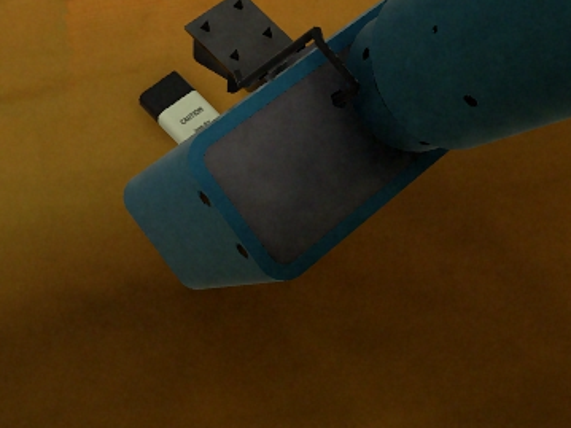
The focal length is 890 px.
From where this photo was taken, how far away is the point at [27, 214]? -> 0.406 m
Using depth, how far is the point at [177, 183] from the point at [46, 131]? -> 0.200 m
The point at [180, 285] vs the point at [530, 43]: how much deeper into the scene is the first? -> 0.218 m
